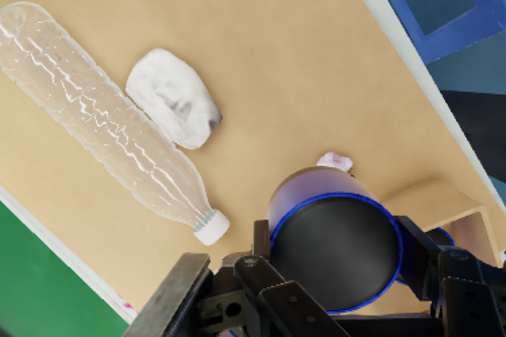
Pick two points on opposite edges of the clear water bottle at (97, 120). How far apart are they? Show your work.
True span ≈ 5.3 cm
Opposite edges: (77, 141), (124, 95)
Apparent span = √((124 − 77)² + (141 − 95)²) = 66 px
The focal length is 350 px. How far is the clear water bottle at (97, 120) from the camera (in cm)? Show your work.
Depth = focal length × true span ÷ apparent span = 350 × 5.3 ÷ 66 = 28.1 cm
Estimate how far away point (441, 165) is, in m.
0.33
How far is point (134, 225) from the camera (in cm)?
36.1
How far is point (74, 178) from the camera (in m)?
0.35
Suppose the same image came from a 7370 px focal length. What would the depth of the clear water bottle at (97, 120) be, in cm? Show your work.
Depth = focal length × true span ÷ apparent span = 7370 × 5.3 ÷ 66 = 591.8 cm
